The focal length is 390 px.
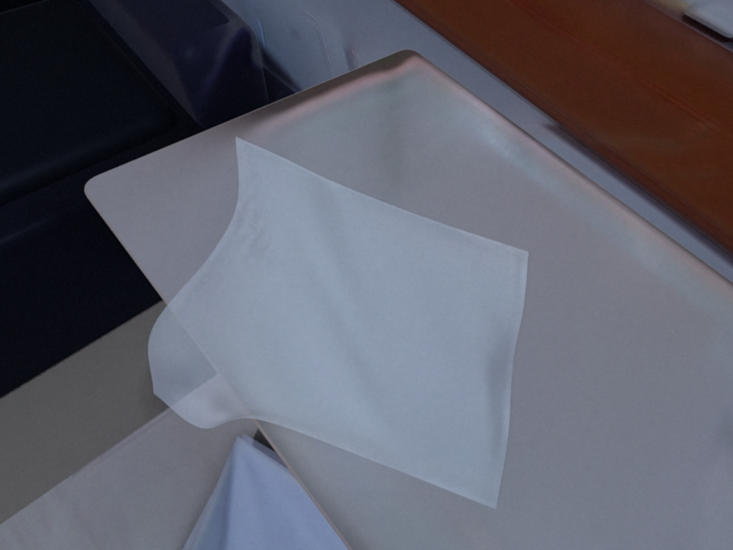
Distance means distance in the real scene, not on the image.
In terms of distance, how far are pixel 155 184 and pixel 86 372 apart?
1.136 m

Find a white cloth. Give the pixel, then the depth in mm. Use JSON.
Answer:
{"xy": [349, 354], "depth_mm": 126}

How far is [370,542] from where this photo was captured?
11.0 cm

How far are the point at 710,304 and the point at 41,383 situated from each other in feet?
4.380

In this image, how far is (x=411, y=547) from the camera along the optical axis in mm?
110

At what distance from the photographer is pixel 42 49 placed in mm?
907

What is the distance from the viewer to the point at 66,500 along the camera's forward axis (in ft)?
0.960

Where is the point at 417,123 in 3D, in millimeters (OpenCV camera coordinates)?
(25, -74, 188)

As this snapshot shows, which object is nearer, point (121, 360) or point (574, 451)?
point (574, 451)

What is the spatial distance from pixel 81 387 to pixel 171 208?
3.728 feet

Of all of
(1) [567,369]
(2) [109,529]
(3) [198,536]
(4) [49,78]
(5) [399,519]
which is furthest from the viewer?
(4) [49,78]

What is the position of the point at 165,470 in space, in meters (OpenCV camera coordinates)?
(-0.156, 0.151, 0.305)

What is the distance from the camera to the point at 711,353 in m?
0.143

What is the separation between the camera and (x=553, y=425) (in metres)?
0.127

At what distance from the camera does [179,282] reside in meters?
0.142

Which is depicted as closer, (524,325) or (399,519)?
(399,519)

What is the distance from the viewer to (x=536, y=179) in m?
0.176

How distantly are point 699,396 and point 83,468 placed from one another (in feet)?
1.270
